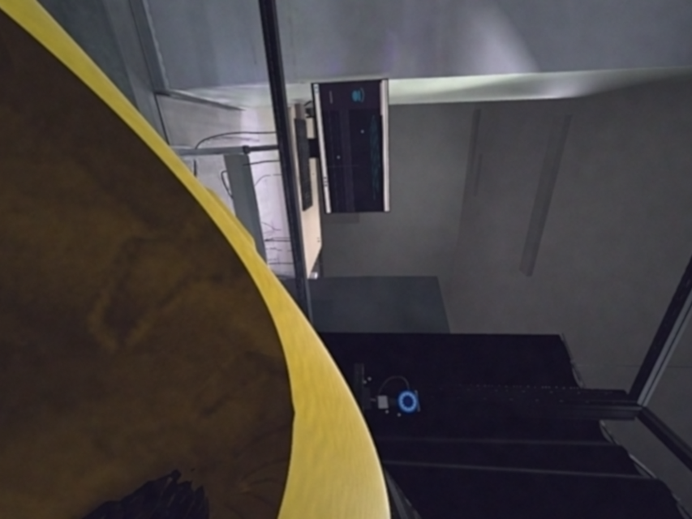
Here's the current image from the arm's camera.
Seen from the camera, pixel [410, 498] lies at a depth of 102.5 centimeters.
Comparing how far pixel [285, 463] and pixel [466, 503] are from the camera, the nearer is pixel [285, 463].
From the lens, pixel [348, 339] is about 163.9 centimeters away.
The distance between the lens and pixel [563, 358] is 148.2 centimeters.
